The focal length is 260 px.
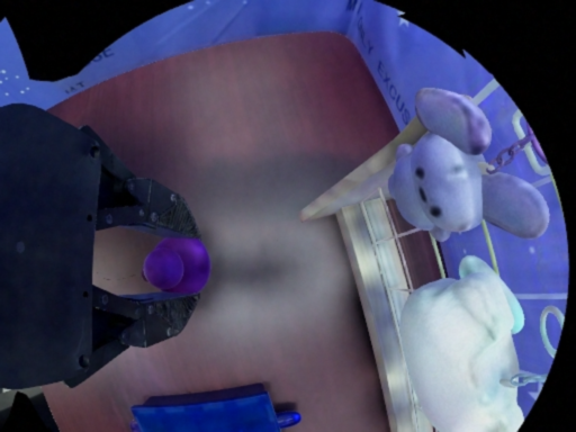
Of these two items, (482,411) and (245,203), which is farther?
(245,203)

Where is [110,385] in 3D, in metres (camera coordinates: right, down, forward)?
(-0.217, 0.207, 0.221)

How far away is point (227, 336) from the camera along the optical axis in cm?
25.1

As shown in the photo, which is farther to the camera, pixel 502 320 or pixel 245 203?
pixel 245 203

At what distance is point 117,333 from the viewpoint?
92 mm

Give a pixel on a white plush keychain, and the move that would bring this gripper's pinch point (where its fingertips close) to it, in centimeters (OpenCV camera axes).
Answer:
[453, 385], offset (15.3, 4.0, -10.2)

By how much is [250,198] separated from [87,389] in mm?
335

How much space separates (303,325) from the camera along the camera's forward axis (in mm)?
260

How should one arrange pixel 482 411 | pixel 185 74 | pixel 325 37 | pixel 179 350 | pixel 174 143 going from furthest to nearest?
pixel 325 37
pixel 185 74
pixel 174 143
pixel 179 350
pixel 482 411

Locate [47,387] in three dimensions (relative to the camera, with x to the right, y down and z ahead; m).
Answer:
(-0.345, 0.246, 0.202)

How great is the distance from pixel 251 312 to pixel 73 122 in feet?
1.25

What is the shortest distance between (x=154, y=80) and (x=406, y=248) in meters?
0.41

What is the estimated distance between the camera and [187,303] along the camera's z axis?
0.16 meters

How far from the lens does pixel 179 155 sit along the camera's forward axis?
11.40 inches

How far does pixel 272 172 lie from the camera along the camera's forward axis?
29.4 centimetres

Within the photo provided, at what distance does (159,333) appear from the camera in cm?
12.1

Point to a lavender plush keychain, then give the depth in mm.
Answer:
[467,190], 89 mm

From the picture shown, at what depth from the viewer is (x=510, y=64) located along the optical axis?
0.01m

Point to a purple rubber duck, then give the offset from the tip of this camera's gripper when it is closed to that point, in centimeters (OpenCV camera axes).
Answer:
(194,268), offset (1.3, -0.2, -1.8)

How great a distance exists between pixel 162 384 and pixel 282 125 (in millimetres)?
340
